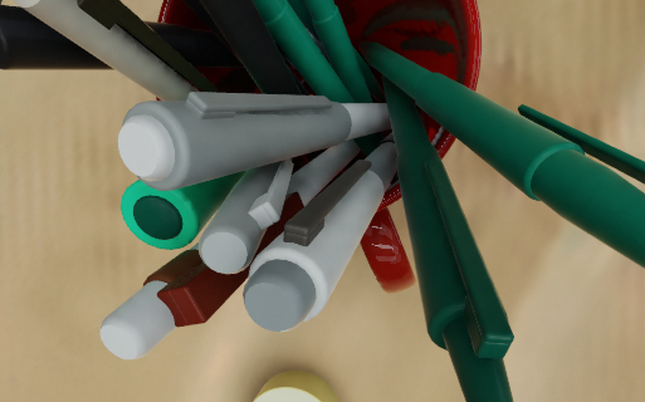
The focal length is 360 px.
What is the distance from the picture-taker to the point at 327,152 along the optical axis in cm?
12.3

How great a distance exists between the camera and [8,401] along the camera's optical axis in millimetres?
208

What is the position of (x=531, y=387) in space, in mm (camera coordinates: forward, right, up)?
(157, 97, -87)

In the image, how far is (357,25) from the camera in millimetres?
158

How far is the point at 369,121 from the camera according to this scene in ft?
0.348

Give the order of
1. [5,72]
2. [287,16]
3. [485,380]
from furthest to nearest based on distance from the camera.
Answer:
[5,72]
[287,16]
[485,380]

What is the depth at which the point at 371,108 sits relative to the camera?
11.2cm

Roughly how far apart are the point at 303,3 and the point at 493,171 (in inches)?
4.17

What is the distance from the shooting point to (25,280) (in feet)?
0.681

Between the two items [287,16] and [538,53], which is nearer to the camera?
[287,16]

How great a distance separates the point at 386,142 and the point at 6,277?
229 mm

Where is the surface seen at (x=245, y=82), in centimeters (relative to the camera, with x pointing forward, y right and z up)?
(15.4, -3.0, 4.7)

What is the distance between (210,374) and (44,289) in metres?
0.107

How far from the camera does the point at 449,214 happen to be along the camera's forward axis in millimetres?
52

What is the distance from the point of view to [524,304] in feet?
0.522

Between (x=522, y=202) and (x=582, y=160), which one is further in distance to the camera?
(x=522, y=202)

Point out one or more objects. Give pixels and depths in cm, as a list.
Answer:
- grey pen (147, 133): 4.2 cm
- dark green marker (477, 353): 3.5 cm
- white pen (79, 3): 6.8 cm

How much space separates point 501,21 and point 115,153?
0.198 m
